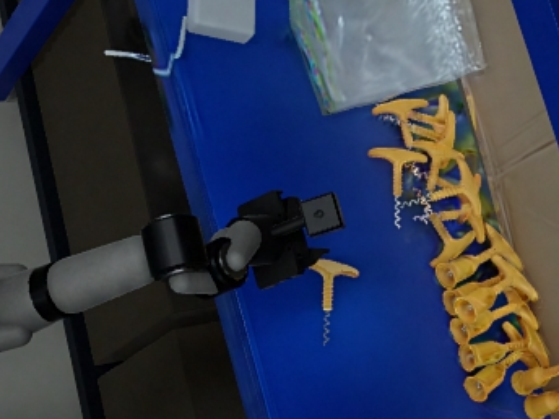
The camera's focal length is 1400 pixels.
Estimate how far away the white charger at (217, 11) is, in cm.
181.8
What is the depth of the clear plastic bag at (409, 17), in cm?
197.1
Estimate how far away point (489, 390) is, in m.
1.77
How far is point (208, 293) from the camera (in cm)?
151.2
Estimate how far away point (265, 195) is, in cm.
162.1
